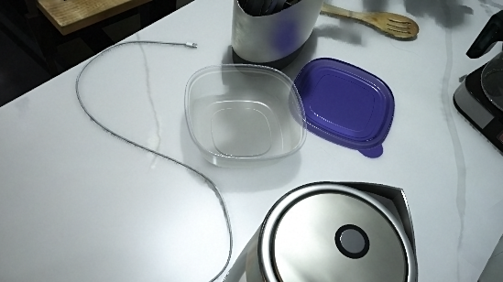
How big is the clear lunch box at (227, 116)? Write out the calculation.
Real span ≈ 16.7 cm
Edges: (185, 116), (305, 116)
Span in the image = 305 - 185 = 120 px
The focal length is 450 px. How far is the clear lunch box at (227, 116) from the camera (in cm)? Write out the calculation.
Depth = focal length * real span / span in the image = 450 * 16.7 / 120 = 62.6 cm
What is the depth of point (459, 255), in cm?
62.6
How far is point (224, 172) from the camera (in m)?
0.62
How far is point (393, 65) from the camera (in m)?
0.81
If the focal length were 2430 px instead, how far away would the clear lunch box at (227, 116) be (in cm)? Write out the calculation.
Depth = focal length * real span / span in the image = 2430 * 16.7 / 120 = 338.2 cm
